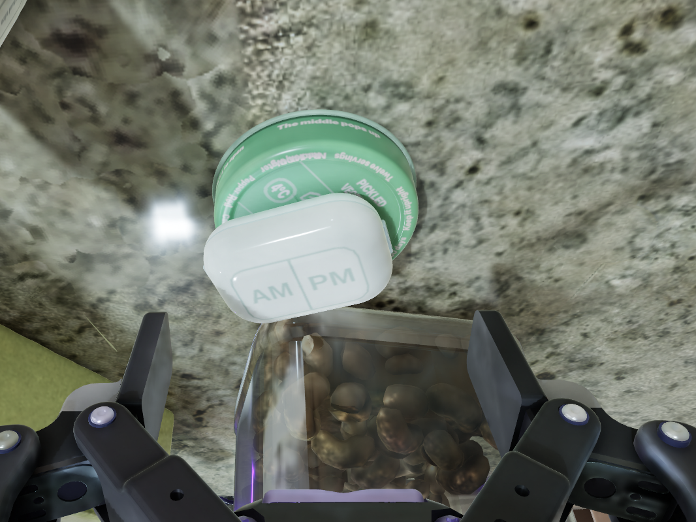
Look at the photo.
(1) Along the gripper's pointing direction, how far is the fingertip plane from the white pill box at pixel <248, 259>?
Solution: Approx. 10 mm
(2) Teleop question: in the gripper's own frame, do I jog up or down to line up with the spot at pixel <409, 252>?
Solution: Down
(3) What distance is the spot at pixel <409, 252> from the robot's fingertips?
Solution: Approx. 72 mm
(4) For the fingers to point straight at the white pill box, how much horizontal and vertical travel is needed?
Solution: Left by 22 mm, up by 13 mm
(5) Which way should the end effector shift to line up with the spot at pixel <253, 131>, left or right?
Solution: Left
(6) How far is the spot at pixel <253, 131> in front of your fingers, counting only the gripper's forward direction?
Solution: Approx. 36 mm
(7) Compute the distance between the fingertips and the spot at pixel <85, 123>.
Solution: Approx. 97 mm
